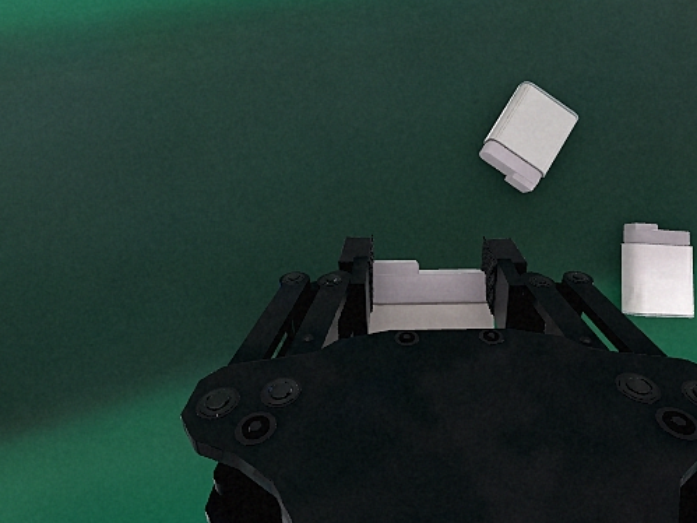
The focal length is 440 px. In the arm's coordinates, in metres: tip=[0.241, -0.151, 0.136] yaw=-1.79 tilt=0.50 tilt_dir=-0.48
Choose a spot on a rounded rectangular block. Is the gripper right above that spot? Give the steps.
Rounded rectangular block: pixel (537, 143)
Going straight down, the gripper lands at: (382, 254)
Gap right in the image ≈ 0.089 m
Gap up in the image ≈ 0.065 m
Image right, in the arm's axes = (cos(yaw), sin(yaw)) = (cos(-1.79), sin(-1.79)) = (-0.217, -0.976)
Image up, in the arm's axes = (-sin(yaw), cos(yaw)) = (0.976, -0.217)
Move = gap right × image right + gap up × image up = 0.089 × (-0.217, -0.976) + 0.065 × (0.976, -0.217) = (0.044, -0.101) m
New position = tip + move = (0.241, -0.151) + (0.044, -0.101) = (0.285, -0.252) m
Distance to move = √(0.044² + (-0.101)²) = 0.110 m
Lined up (within 0.02 m)? 0.110 ≥ 0.02, so no
